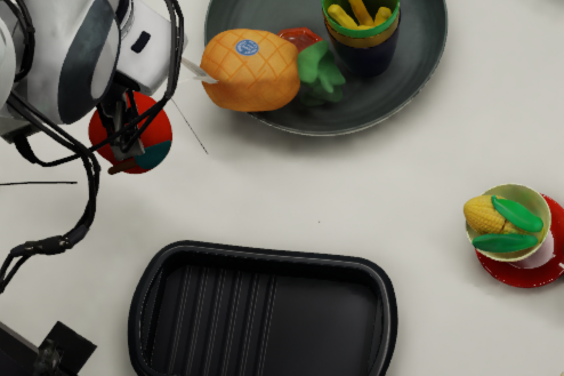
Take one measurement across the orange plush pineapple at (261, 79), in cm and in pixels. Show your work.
True size ≈ 7.9 cm
Edges: (257, 110), (268, 32)
Apparent size = sqrt((268 - 257)^2 + (110 - 32)^2) = 79 px
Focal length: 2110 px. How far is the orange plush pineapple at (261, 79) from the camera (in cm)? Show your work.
Depth = focal length * true size / apparent size = 2110 * 7.9 / 79 = 211.0 cm
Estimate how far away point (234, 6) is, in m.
2.21
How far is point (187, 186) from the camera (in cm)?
212.7
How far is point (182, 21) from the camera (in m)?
1.83
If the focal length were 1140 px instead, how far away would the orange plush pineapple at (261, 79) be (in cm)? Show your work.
Depth = focal length * true size / apparent size = 1140 * 7.9 / 79 = 114.0 cm
